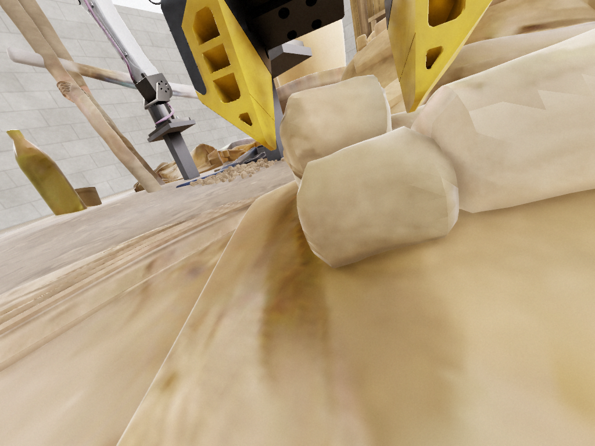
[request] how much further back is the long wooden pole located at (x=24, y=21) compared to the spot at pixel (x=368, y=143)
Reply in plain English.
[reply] Just about 51.4 cm.
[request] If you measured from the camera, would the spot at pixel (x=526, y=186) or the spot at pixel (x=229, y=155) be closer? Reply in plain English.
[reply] The spot at pixel (x=526, y=186), it seems.
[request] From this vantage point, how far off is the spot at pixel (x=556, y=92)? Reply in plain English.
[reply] It's roughly 4.5 cm from the lens.
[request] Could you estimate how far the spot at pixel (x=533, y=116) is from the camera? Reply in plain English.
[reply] Maybe 4.6 cm.
